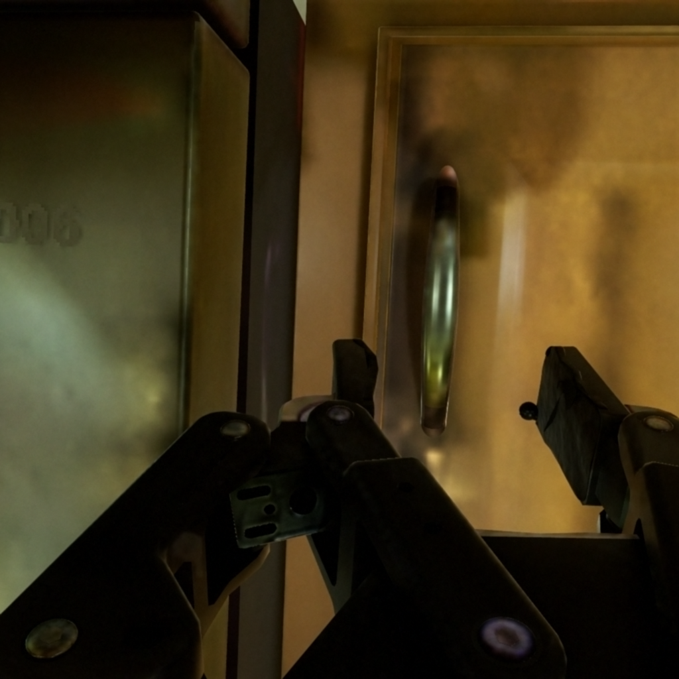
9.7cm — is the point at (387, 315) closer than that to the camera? No.
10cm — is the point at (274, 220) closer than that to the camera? No.
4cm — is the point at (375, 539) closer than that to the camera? No.
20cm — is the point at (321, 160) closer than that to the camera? No.
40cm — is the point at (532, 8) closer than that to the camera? Yes.
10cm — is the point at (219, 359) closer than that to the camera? No.
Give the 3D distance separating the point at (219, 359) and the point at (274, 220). The segment joining the point at (219, 359) and the point at (274, 220) has a length of 7.1cm.
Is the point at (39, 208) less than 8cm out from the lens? No.
